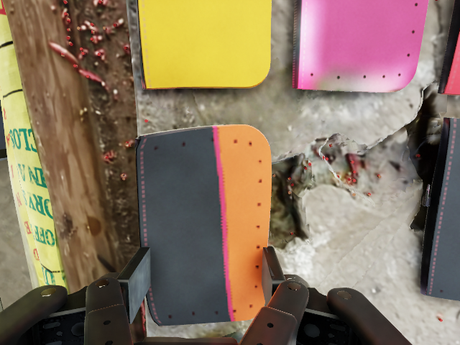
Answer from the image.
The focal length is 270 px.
Along the camera's viewing axis, the flat leather panel at (179, 176) is 0.140 m out.
Side to side, the width of the flat leather panel at (179, 176) is about 0.071 m.
The maximum extent of the flat leather panel at (179, 176) is roughly 0.111 m.
